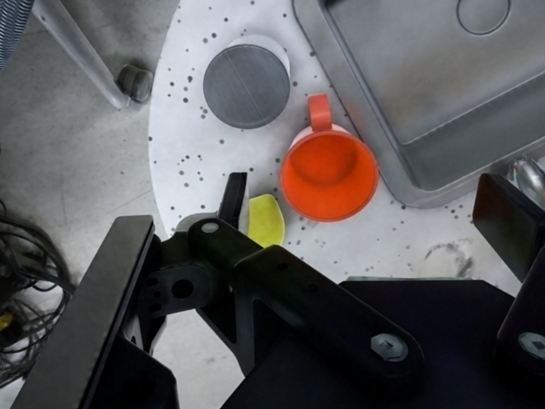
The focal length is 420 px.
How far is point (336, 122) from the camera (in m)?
0.278
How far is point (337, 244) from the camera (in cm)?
30.8
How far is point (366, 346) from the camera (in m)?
0.070
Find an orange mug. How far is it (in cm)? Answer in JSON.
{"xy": [339, 164], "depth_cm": 28.3}
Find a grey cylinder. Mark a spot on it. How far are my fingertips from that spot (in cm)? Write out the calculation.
Where the fingertips would meet: at (356, 179), depth ~ 17.0 cm
Grey cylinder: at (250, 95), depth ~ 20.9 cm
Ahead = object depth - fingertip depth = 20.9 - 17.0 = 3.9 cm
Right of the fingertips ~ -4.6 cm
Down from the fingertips ~ -3.9 cm
Distance = sqrt(ahead**2 + right**2 + down**2) = sqrt(3.9**2 + (-4.6)**2 + (-3.9)**2) = 7.2 cm
